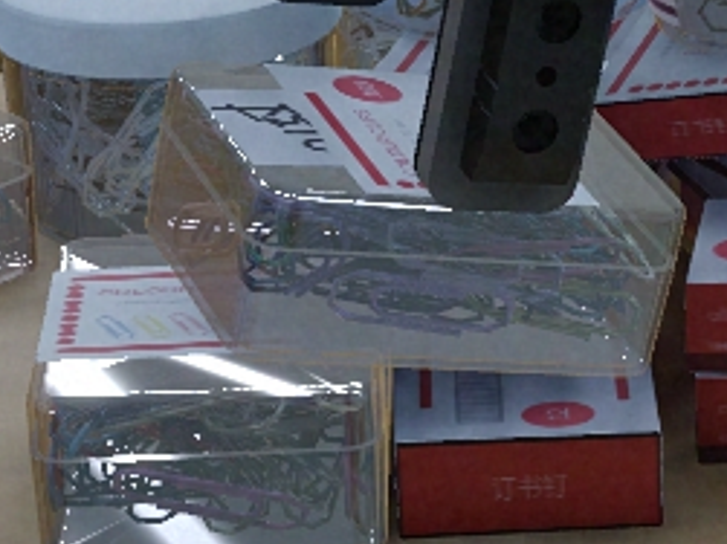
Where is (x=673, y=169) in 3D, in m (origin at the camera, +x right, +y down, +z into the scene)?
(0.051, -0.017, 0.750)

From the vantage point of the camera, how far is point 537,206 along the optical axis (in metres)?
0.625

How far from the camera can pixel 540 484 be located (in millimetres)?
656

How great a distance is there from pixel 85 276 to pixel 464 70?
0.324 ft

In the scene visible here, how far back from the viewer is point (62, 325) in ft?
2.202

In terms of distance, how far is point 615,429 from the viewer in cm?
65.4

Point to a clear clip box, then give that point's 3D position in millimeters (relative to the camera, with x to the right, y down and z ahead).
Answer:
(580, 322), at (31, 7, 656)

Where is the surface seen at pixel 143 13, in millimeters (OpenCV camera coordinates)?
(-37, -43, 757)

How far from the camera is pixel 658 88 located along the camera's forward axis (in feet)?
2.281

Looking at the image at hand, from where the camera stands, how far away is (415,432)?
65.7cm

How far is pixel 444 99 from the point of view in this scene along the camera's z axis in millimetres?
613

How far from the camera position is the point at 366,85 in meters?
0.678
